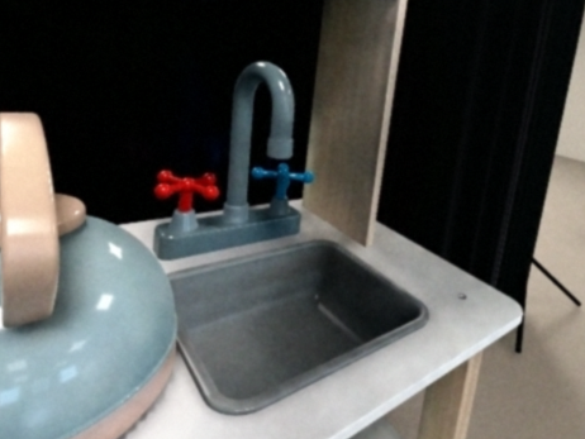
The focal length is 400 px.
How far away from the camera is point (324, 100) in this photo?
1.403ft

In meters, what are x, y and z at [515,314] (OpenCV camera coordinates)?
(0.185, 0.072, 0.305)

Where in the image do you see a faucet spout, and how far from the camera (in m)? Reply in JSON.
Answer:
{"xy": [251, 81], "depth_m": 0.338}

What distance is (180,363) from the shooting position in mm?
271

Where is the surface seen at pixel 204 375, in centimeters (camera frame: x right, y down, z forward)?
(-3.5, 7.5, 25.8)

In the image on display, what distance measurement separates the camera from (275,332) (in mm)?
384

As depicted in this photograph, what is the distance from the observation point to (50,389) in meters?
0.20

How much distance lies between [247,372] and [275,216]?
0.437 ft

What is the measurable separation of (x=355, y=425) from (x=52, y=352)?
13.8 centimetres

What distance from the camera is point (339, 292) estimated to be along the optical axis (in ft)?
1.30

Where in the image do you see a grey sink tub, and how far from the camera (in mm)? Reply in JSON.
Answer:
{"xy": [280, 316], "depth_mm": 400}

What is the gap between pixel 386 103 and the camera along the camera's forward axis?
0.35 meters

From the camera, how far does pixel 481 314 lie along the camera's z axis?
1.004 feet

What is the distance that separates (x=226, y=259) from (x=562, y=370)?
153.0 cm

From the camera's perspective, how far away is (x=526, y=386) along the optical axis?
52.07 inches

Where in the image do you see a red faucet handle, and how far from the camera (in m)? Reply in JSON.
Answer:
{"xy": [207, 179], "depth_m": 0.385}
